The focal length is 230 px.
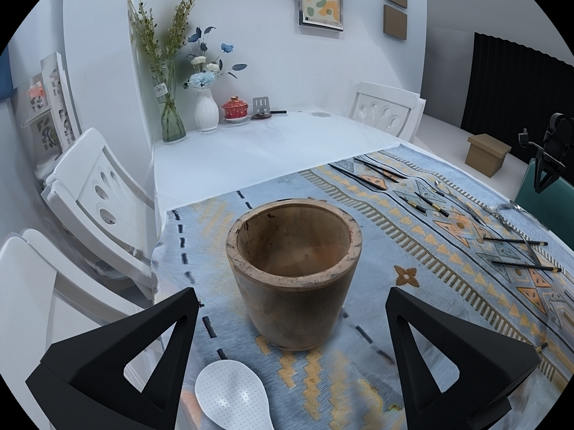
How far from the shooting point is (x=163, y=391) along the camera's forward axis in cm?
6.6

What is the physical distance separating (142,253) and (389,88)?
1024 millimetres

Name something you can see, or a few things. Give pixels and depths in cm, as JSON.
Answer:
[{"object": "brown utensil cup", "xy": [314, 250], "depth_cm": 21.4}, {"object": "white vase", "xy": [209, 115], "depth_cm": 72.0}, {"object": "green glass vase", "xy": [164, 93], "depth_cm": 60.5}, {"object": "white rice paddle", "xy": [240, 389], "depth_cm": 16.1}, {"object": "white chair", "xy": [132, 227], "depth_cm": 41.3}]

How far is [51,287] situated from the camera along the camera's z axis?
11.5 cm

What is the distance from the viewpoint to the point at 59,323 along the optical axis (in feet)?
0.366

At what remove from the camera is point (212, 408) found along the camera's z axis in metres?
0.142

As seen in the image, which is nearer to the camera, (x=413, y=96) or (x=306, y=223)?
(x=306, y=223)

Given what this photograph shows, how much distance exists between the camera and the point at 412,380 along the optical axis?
6.8cm

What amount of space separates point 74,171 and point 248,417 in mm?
417

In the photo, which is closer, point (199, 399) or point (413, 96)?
point (199, 399)

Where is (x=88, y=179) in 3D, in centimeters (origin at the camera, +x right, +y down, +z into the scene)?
(-38.2, -6.9, 31.3)

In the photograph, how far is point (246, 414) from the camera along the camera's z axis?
14.1 centimetres

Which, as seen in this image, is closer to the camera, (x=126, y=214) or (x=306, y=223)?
(x=306, y=223)

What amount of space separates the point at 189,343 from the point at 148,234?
1.534 feet

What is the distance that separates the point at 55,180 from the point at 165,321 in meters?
0.325

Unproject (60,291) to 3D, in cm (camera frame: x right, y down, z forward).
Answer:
(-24.0, 8.1, 14.3)

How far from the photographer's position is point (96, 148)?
0.374 meters

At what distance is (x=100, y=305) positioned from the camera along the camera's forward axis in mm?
180
